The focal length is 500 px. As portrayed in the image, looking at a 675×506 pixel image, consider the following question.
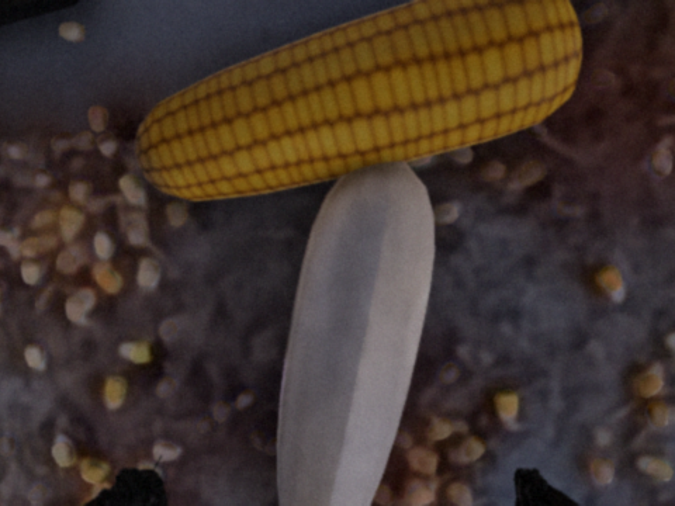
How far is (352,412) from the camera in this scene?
0.500 ft

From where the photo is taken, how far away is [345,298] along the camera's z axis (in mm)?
149

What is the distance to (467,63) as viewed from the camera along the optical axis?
0.138m

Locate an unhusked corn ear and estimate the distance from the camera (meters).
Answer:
[364, 384], 0.151 meters

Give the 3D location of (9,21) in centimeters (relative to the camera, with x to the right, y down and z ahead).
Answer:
(-11.6, -8.2, 17.5)

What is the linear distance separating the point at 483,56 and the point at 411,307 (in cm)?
7.4

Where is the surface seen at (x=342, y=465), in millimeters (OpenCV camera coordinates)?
(1, 67, 156)

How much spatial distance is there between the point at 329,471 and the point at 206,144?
0.108 meters

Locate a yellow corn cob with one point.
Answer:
(194, 149)

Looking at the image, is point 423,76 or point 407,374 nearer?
point 423,76

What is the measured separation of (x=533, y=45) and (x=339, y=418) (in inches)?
4.77

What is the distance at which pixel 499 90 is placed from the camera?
14.1 centimetres

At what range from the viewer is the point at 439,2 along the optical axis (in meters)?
0.143

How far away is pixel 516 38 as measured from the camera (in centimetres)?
13.7

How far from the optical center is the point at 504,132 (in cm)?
15.7

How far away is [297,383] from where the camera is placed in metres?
0.159

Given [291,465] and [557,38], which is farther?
[291,465]
